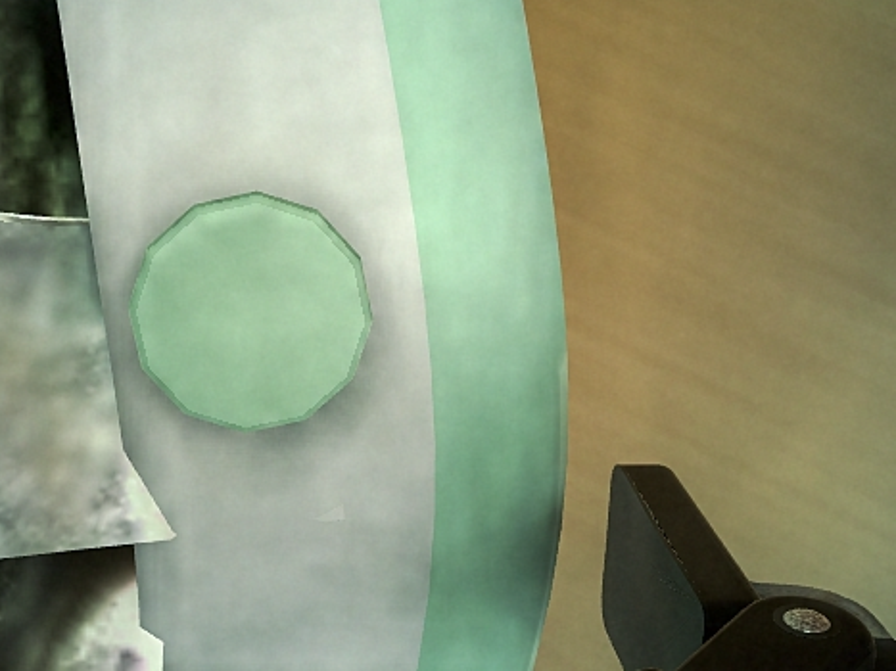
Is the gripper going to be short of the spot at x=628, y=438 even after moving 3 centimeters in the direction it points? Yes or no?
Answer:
Yes
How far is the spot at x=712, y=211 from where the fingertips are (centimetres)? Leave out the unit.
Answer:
10.2
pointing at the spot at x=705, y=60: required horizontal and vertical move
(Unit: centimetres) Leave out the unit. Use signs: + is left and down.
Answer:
-7.5, -5.0
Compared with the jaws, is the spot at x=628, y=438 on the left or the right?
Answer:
right
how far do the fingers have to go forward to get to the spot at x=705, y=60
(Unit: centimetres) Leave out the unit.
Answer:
6.8
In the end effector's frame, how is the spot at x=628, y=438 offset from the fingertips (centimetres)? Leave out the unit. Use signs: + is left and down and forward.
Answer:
-6.3, 1.5, 5.5
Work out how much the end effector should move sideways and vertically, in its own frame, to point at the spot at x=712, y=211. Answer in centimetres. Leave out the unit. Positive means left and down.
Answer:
-7.7, -2.4
